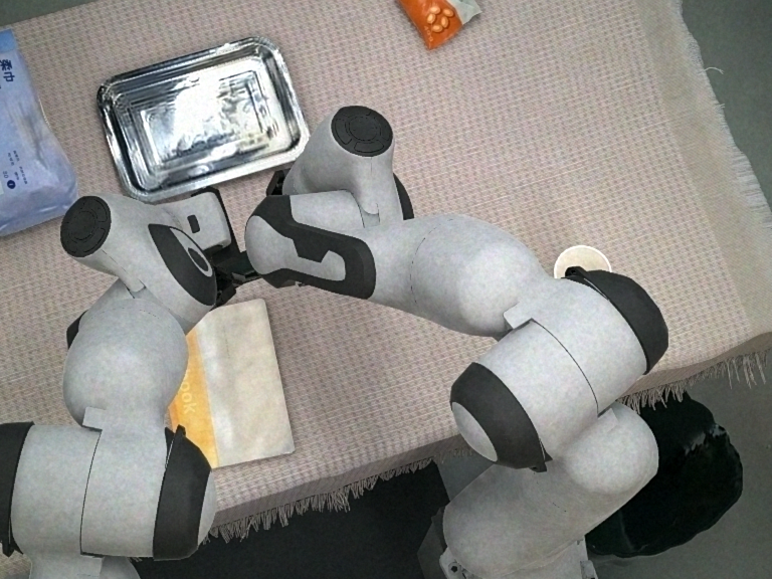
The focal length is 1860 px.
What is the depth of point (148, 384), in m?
1.673
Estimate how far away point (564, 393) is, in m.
1.672
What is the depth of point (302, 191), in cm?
208.9
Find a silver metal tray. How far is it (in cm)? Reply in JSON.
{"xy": [164, 133], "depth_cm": 247.4}
